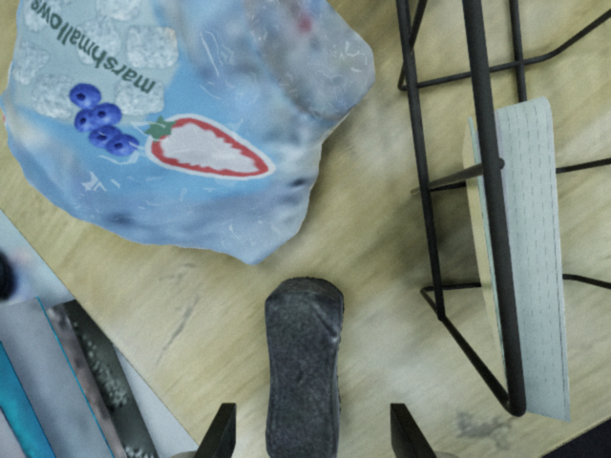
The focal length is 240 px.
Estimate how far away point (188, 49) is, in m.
0.100
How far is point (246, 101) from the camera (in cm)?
10.6
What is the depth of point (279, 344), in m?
0.156
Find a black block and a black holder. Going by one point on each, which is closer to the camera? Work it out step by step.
Black block: pixel (305, 307), depth ≈ 15.1 cm
Black holder: pixel (497, 209), depth ≈ 5.7 cm
Compare the depths: 5.7 < 15.1
Closer: black holder
